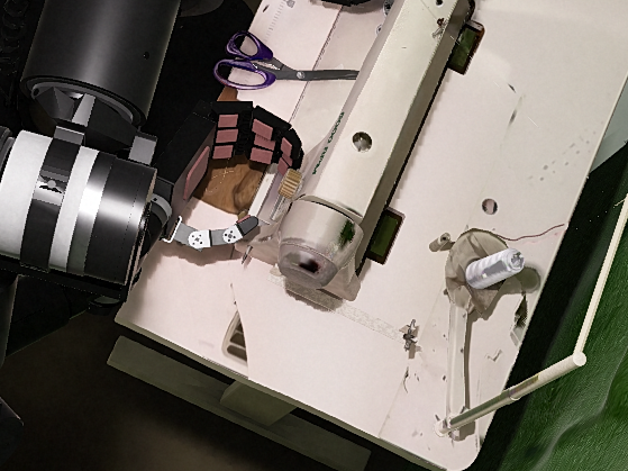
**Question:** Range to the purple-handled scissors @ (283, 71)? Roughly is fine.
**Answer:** 2.7 m

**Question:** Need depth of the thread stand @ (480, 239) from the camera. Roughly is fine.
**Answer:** 2.6 m

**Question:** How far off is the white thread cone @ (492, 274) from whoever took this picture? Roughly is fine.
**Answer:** 2.6 m

